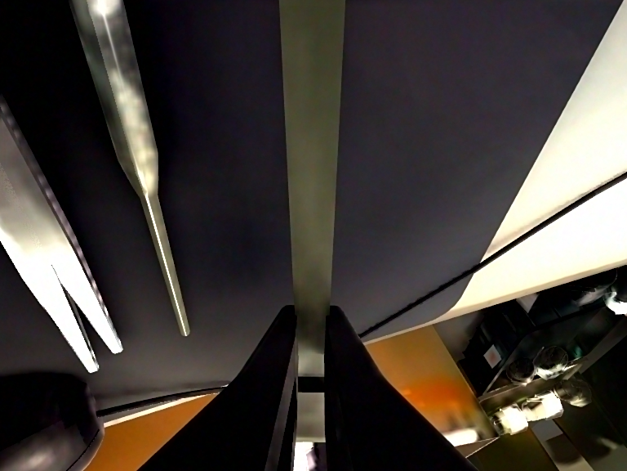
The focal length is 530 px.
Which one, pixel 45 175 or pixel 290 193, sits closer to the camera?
pixel 290 193

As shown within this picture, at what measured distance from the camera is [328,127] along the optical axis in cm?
6.9

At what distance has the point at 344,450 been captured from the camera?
0.230 ft

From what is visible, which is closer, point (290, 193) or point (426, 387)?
point (290, 193)

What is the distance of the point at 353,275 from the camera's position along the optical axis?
0.19 meters

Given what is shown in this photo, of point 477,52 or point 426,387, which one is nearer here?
point 477,52

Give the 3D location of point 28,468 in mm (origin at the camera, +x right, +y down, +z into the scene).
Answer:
(-86, 70, 159)

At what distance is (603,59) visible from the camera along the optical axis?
0.15m

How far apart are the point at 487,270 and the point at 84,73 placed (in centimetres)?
18.8

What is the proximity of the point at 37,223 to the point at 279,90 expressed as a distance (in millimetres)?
59

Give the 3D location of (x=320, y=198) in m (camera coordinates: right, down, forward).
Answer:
(0.001, -0.006, 0.080)

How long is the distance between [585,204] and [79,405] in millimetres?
207

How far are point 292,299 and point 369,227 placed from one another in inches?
1.55

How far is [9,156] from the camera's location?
98 mm

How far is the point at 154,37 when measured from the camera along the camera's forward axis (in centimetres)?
9.8

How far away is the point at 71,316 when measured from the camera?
141mm

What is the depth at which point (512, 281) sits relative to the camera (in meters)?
0.26

